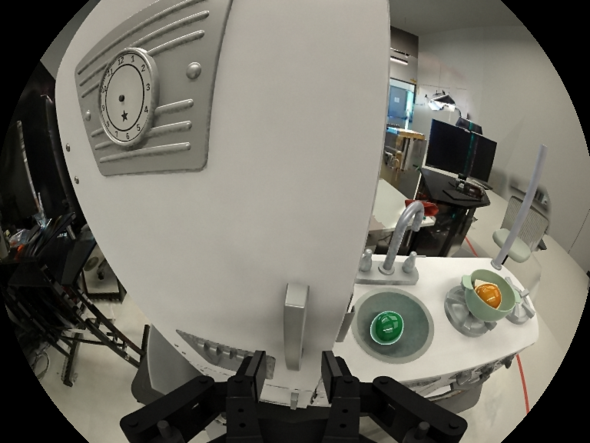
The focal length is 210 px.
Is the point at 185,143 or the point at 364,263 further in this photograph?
the point at 364,263

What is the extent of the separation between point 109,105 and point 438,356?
48.1 centimetres

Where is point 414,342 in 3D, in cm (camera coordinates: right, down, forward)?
(22.6, 22.8, 30.1)

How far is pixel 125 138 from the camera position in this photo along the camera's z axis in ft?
0.269

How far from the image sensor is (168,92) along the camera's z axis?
70mm

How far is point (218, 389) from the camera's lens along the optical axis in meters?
0.079

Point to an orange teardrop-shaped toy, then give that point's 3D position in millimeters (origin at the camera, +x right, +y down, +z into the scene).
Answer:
(493,292), at (340, 122, 225)

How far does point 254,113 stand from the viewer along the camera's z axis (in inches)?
2.94

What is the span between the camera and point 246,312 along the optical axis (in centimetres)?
15.2

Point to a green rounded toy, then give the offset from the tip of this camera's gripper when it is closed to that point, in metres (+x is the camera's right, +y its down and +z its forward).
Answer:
(382,331), offset (0.156, 0.092, 0.188)

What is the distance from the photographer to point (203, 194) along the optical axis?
0.324ft

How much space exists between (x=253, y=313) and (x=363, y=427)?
3.715 ft

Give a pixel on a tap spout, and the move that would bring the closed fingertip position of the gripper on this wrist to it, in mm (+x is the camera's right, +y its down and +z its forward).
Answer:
(397, 235), offset (188, -75, 226)

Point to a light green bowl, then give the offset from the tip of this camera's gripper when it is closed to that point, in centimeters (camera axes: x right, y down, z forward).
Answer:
[471,295], offset (31.4, 3.1, 13.7)

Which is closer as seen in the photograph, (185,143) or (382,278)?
(185,143)

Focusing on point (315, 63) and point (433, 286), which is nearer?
point (315, 63)

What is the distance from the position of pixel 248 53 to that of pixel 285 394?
1.663ft

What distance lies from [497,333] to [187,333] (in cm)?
55.7

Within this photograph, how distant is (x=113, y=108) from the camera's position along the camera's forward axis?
0.072 meters

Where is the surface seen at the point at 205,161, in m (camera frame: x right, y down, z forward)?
(-0.041, -0.028, 0.087)

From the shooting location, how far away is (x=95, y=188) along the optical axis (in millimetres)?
111

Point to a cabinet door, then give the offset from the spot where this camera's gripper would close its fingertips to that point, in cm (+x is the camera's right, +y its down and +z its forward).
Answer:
(269,394), offset (-5.8, 29.7, 23.8)
